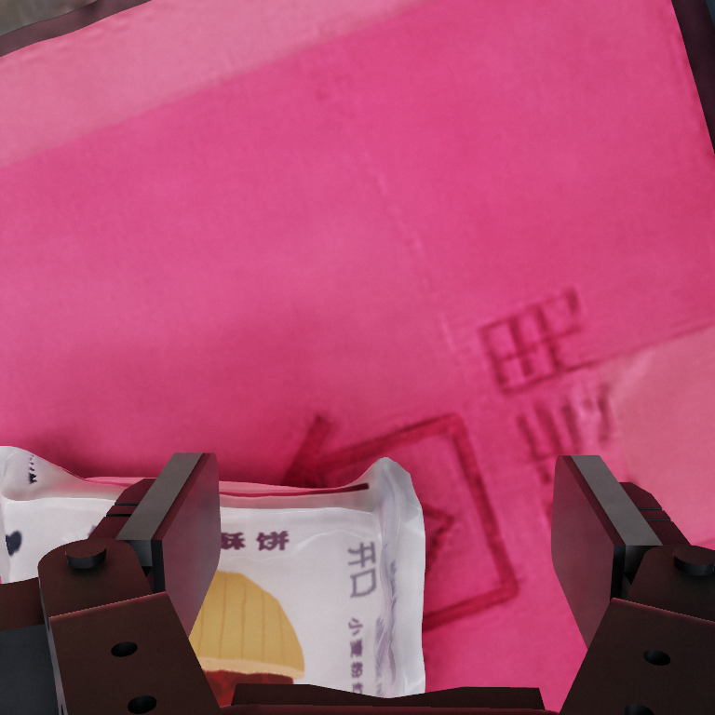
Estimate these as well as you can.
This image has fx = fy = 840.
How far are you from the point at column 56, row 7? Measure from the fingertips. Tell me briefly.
I'd put it at 14.1 cm.

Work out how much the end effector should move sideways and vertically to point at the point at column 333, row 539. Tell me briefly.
Jog 1.1 cm left and 2.3 cm down.

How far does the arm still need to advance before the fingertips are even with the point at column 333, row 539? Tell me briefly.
Estimated 3.2 cm.

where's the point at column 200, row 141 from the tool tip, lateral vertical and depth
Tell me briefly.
4.5 cm left, 6.3 cm up and 6.7 cm forward in the gripper frame.

